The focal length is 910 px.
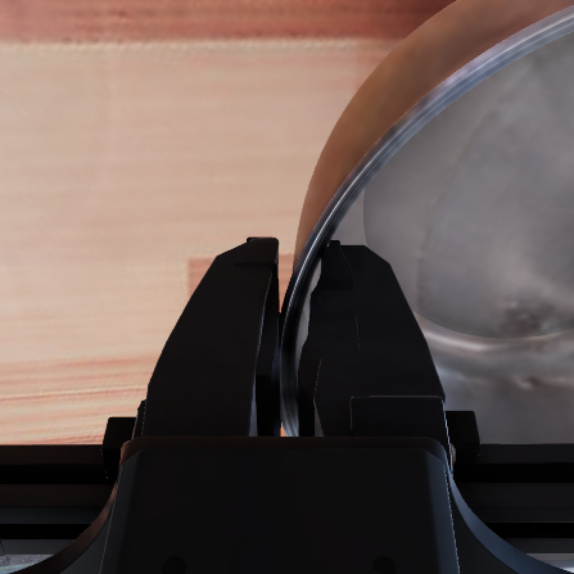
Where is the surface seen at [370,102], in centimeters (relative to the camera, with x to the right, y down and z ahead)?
(1.2, -2.7, 13.3)

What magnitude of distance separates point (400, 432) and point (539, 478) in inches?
0.89

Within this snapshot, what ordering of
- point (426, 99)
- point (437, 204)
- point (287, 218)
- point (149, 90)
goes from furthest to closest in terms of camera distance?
point (287, 218) > point (149, 90) > point (437, 204) > point (426, 99)

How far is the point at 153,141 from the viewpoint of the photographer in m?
0.217

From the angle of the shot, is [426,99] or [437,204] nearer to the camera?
[426,99]

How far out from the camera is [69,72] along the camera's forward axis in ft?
0.667

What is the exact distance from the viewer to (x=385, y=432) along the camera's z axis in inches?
4.32

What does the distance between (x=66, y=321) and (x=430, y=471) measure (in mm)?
182

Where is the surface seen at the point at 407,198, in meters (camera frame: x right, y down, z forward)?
(0.023, -0.017, 0.174)

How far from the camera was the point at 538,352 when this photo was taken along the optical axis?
202 millimetres

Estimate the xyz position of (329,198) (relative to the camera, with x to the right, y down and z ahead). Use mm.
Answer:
(6, -13, 131)

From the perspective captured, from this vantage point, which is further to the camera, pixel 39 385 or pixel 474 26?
pixel 39 385

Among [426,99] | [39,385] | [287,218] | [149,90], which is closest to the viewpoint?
[426,99]

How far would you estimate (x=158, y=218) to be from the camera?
9.06 inches

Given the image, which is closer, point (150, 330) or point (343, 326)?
point (343, 326)

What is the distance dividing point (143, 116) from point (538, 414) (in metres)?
0.112

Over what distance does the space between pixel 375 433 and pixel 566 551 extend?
0.102ft

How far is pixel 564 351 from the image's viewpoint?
20.2cm

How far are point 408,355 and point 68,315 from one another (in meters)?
0.143

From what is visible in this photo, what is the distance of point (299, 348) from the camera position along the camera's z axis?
0.156m

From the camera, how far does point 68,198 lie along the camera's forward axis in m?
0.223

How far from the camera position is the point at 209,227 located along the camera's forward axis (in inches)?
9.21

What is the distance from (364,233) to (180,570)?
114 millimetres
